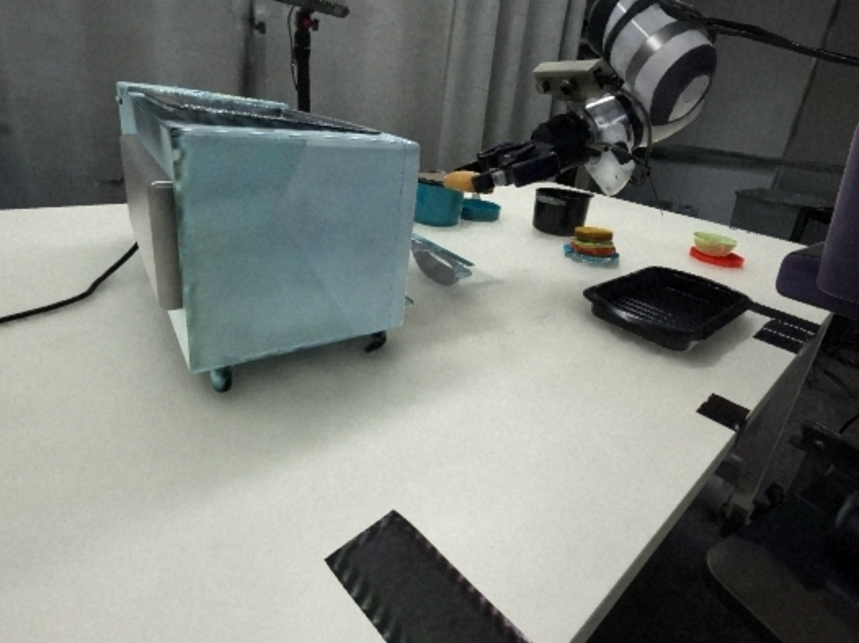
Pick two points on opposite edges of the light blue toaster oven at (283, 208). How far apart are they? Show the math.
Physical size ≈ 21.5 cm
Edges: (139, 245), (417, 174)
Apparent size = √((417 - 139)² + (245 - 174)²) = 287 px
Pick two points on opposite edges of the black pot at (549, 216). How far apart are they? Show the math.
Physical size ≈ 10.5 cm
Edges: (534, 208), (585, 216)
Apparent size = √((585 - 534)² + (216 - 208)²) = 52 px
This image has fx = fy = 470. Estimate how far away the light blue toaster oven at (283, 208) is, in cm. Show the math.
Depth = focal length × physical size / apparent size = 470 × 21.5 / 287 = 35.2 cm
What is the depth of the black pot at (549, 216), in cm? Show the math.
Depth = focal length × physical size / apparent size = 470 × 10.5 / 52 = 94.9 cm
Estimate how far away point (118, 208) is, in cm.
78.7
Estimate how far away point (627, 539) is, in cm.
28.8
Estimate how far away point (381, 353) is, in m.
0.453
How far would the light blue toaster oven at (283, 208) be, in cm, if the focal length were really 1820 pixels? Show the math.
Depth = focal length × physical size / apparent size = 1820 × 21.5 / 287 = 136.3 cm
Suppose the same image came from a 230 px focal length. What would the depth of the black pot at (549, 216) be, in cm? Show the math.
Depth = focal length × physical size / apparent size = 230 × 10.5 / 52 = 46.4 cm
